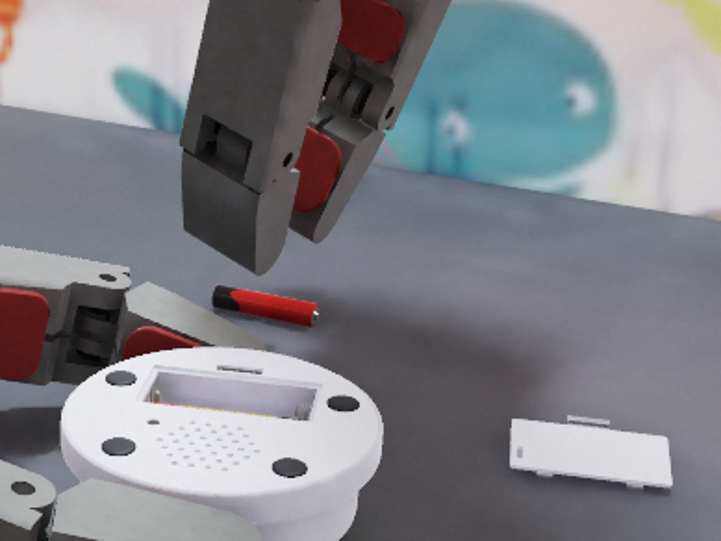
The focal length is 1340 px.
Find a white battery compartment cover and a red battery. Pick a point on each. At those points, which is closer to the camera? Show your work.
White battery compartment cover: pixel (595, 458), depth ~ 43.5 cm
Red battery: pixel (291, 312), depth ~ 53.4 cm
Depths: 43.5 < 53.4
Closer: white battery compartment cover
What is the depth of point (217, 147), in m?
0.470
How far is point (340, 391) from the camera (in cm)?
38.7
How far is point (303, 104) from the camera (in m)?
0.448
